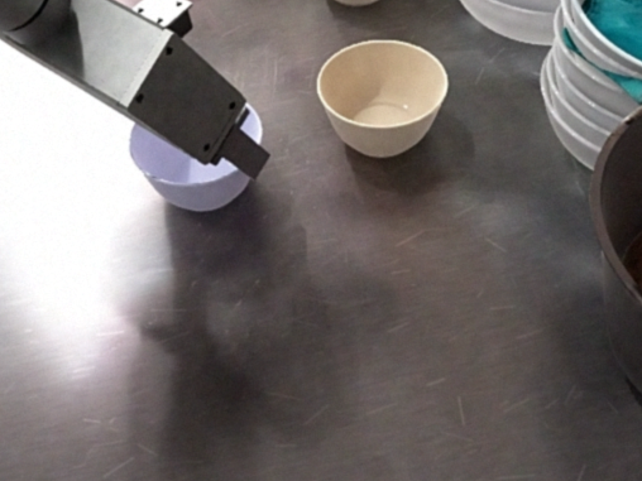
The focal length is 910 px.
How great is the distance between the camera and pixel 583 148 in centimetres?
60.8

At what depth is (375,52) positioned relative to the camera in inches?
27.08

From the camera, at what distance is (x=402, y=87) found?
698 millimetres

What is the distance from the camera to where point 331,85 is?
67.9 cm

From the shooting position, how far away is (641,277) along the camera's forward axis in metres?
0.53

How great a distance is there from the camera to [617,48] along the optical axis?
1.795ft

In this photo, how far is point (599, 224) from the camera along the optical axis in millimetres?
469

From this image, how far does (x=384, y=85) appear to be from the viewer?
2.301 ft

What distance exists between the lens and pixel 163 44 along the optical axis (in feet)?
1.44
